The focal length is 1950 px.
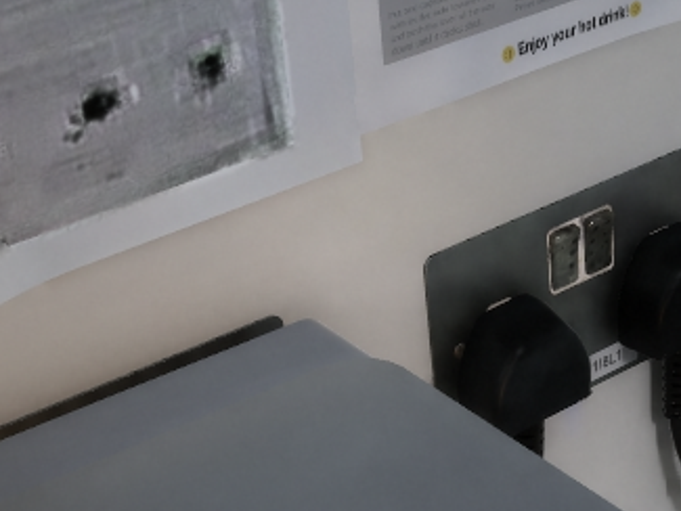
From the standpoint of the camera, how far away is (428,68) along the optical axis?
66.6cm

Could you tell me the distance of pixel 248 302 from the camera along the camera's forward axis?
25.78 inches

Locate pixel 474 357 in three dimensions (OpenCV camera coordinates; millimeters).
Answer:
(49, 37, 712)

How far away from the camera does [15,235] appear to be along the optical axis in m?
0.592

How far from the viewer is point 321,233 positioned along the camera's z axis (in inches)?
26.11

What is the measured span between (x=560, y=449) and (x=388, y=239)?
0.463 ft

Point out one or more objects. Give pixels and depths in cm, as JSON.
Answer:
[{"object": "socket", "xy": [512, 254], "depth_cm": 71.7}]

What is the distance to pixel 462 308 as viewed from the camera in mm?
711

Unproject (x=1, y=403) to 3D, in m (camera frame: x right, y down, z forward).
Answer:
(-0.106, 0.046, 0.611)

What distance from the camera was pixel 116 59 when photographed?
0.592 metres

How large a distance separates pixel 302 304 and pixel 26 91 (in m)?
0.138

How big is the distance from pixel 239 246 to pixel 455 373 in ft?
0.384

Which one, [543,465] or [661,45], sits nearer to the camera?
[543,465]

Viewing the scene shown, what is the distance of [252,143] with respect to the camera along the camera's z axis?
632 millimetres

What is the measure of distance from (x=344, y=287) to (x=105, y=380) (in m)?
0.094

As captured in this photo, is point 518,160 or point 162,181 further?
point 518,160

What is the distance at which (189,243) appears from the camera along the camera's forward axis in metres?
0.632

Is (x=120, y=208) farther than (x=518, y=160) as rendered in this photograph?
No
